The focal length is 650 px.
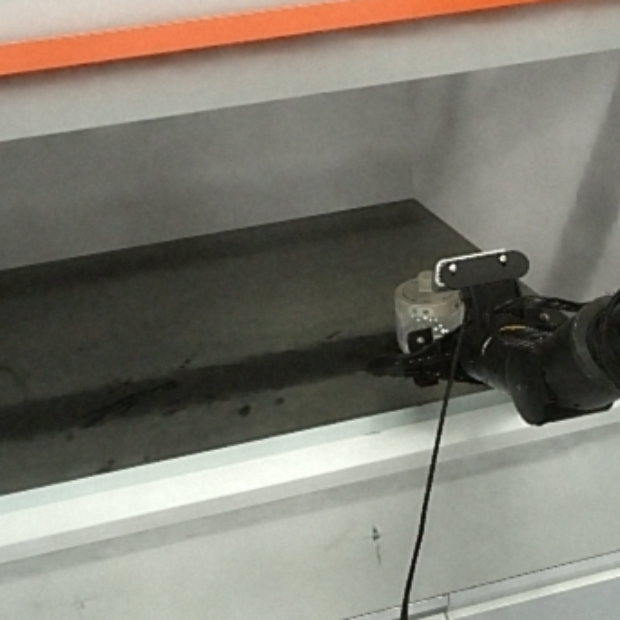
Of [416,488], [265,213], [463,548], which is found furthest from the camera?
[265,213]

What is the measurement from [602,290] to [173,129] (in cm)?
81.6

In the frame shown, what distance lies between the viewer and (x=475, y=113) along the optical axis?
0.987m

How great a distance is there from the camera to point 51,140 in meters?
1.185

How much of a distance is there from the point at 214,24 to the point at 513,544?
0.611 m

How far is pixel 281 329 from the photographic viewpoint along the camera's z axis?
0.899 meters

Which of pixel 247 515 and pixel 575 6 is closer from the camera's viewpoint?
pixel 575 6

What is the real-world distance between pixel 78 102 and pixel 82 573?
0.437 metres

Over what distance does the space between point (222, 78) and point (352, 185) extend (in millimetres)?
834

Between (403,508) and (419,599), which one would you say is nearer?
(403,508)

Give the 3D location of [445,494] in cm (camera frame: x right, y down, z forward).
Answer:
(14.1, 19.2, 67.7)

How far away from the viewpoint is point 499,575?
2.444 ft

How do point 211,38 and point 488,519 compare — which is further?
point 488,519

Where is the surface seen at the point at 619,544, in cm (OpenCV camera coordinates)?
(36.3, 27.6, 76.1)

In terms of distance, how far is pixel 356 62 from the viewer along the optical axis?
521 mm

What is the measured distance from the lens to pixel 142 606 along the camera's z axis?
0.665 meters

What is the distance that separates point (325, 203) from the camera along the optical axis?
1.330m

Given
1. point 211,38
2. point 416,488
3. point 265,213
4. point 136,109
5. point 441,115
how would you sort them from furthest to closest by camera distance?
point 265,213
point 441,115
point 416,488
point 136,109
point 211,38

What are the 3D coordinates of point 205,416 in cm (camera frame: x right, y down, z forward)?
(-11.6, 11.9, 73.2)

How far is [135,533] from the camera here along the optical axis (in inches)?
24.60

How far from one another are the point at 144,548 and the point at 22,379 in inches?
13.43

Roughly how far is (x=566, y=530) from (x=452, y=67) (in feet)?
1.704

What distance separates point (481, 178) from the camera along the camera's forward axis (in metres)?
1.012
